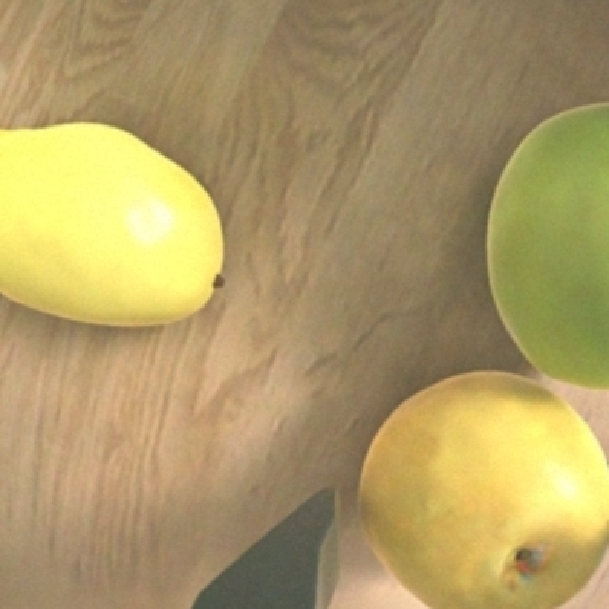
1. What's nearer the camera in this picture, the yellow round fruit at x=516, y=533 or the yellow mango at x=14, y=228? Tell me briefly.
The yellow round fruit.
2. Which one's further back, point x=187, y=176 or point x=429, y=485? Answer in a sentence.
Point x=187, y=176 is farther.
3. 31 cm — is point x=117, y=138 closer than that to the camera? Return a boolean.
True
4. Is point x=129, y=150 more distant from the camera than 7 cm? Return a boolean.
True
